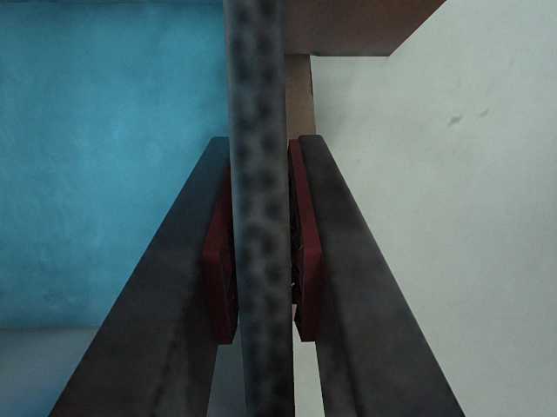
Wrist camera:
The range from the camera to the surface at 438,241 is 17.2 cm.
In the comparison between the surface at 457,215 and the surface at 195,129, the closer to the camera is the surface at 195,129.
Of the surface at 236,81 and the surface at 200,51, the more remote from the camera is the surface at 200,51.
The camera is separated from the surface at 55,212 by 9.4 cm.
